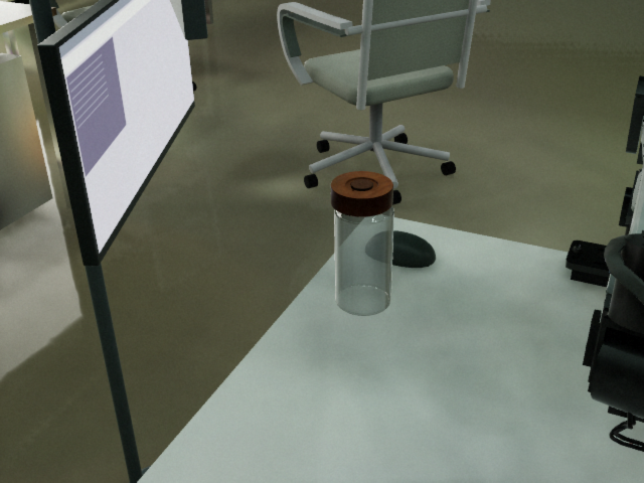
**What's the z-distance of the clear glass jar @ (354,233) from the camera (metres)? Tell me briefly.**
That's 0.947m.

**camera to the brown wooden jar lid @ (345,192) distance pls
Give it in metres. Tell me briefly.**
Around 0.934m.

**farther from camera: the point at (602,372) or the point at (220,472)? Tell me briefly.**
The point at (220,472), it's more distant.

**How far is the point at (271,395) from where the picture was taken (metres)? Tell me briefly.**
Approximately 0.881m.

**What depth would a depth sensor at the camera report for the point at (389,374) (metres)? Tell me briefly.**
It's roughly 0.909m from the lens.

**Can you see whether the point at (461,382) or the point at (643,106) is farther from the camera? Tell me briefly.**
My answer is the point at (461,382).

